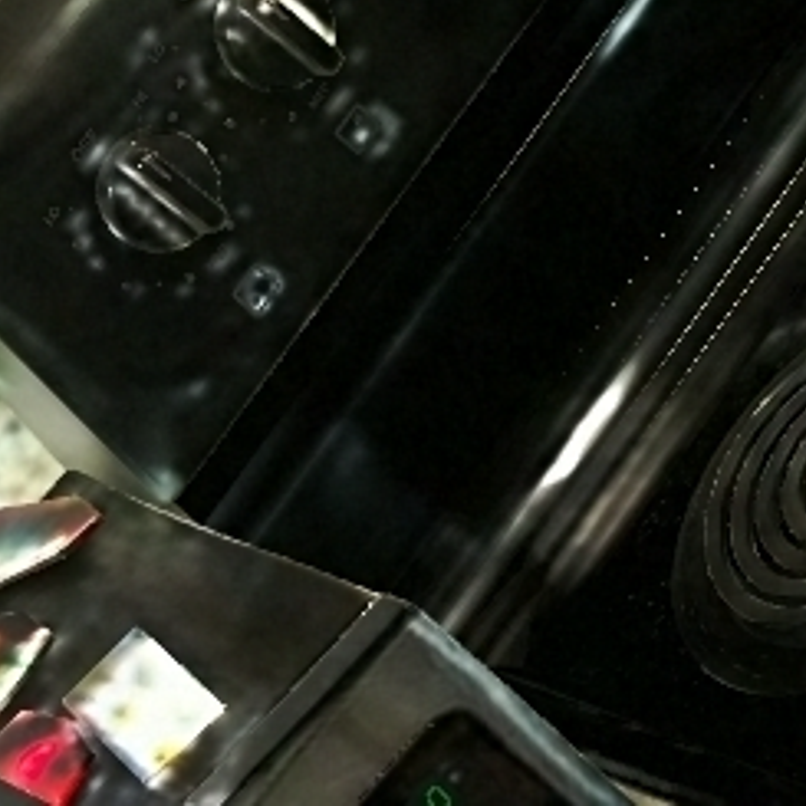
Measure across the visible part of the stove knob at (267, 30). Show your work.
True size ≈ 4.5 cm
Opposite edges: (217, 47), (330, 10)
Apparent size = √((330 − 217)² + (47 − 10)²) = 119 px
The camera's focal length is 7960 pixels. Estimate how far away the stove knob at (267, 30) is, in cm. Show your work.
Distance from the camera = focal length × true size ÷ apparent size = 7960 × 4.5 ÷ 119 = 301.0 cm
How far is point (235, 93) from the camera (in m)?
2.939
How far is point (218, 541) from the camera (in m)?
2.738
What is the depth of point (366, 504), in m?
3.029
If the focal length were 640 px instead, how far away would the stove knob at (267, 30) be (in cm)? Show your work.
Distance from the camera = focal length × true size ÷ apparent size = 640 × 4.5 ÷ 119 = 24.2 cm
